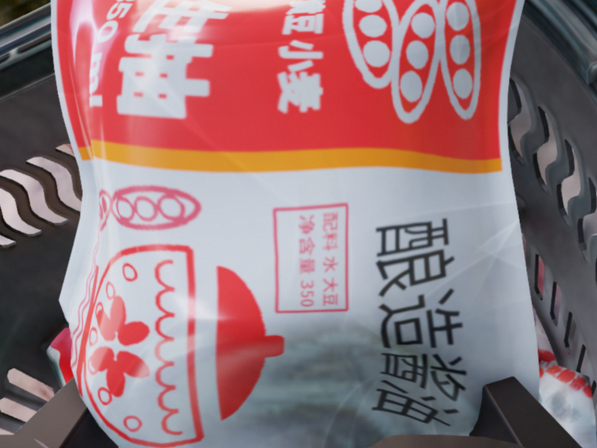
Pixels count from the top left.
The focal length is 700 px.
Depth of point (56, 94) from the viewer?
The camera is 41.1 cm from point (56, 94).

Depth of point (511, 418) from the viewer?
The camera is 12.3 cm from point (511, 418).

Depth of point (219, 97) from the viewer?
The camera is 12.1 cm from point (219, 97).

Depth of point (459, 320) from the viewer?
The camera is 12.9 cm from point (459, 320).

Depth of point (7, 231) from the viewer?
The camera is 48.8 cm from point (7, 231).

Depth of point (430, 284) from the viewer?
The camera is 12.6 cm from point (430, 284).

What depth does the camera see point (142, 156) at?
Looks like 12.1 cm.

